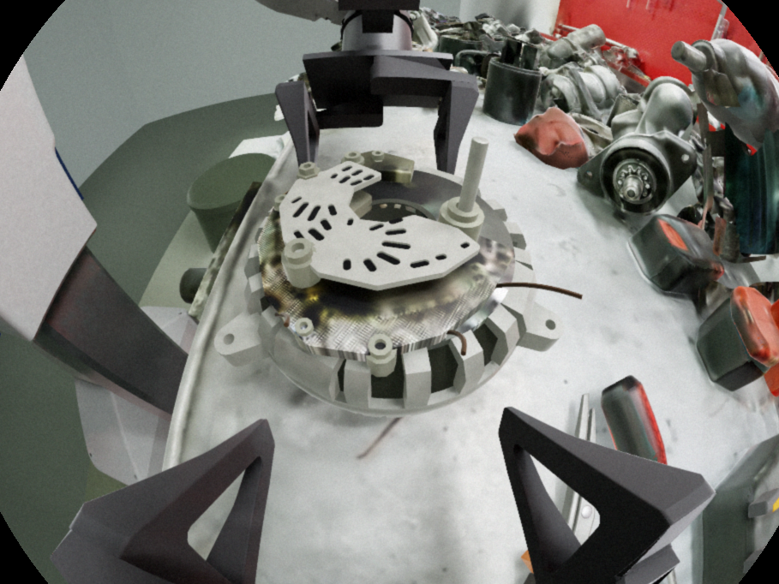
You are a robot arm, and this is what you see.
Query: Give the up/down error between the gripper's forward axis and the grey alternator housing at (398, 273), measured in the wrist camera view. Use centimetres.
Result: up 5.7 cm
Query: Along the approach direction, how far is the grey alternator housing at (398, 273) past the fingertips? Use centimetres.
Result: 0.7 cm
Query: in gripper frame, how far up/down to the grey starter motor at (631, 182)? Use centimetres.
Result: up 11.1 cm
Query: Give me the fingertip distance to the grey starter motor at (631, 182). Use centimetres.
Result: 28.6 cm
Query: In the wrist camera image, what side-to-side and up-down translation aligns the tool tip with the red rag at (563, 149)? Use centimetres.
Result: right 20.7 cm / up 14.6 cm
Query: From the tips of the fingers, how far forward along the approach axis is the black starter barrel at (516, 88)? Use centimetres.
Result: 31.3 cm
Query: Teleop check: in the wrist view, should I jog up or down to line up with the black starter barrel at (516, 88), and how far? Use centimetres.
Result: up 24.1 cm
